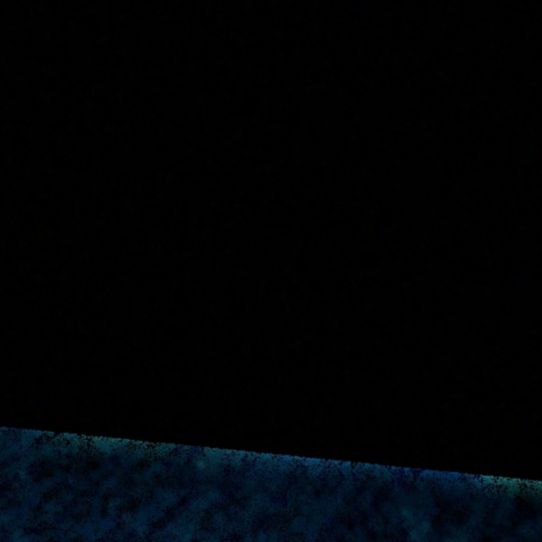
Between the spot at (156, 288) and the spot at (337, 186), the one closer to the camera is the spot at (337, 186).
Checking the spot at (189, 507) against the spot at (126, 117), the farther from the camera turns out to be the spot at (189, 507).
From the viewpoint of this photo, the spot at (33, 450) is 28.1 inches away.
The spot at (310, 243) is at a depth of 11.8 inches.
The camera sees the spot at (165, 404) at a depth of 23.3 inches.
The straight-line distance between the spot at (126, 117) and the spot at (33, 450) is 31.4 inches.
